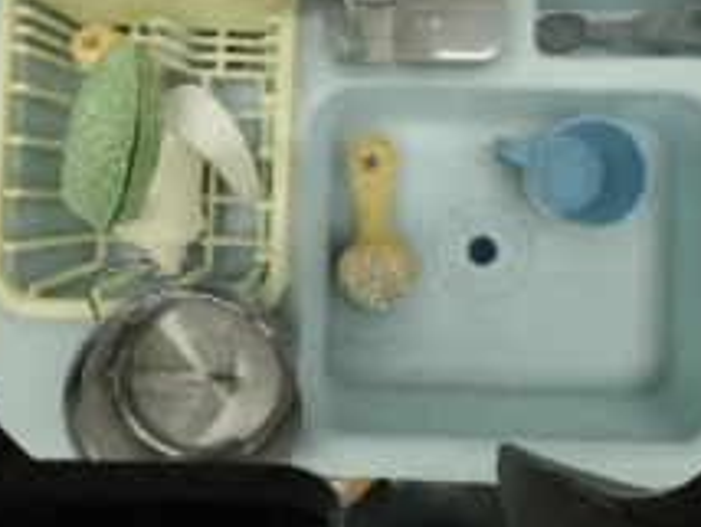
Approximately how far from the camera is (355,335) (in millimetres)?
313

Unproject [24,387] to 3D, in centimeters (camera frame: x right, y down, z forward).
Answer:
(-15.2, 5.1, 26.3)

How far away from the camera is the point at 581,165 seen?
0.286 metres

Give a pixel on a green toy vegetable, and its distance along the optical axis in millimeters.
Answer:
(122, 83), 225 millimeters

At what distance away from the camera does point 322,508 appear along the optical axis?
0.139ft

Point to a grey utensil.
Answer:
(676, 31)

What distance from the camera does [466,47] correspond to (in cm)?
21.1

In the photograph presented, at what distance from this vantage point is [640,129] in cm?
28.1

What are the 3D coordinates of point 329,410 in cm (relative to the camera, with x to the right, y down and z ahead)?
(-0.8, 6.6, 27.7)

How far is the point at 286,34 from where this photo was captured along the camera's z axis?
22.2 cm

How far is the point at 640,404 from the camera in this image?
0.290m

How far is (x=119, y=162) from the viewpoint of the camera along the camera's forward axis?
0.766 ft
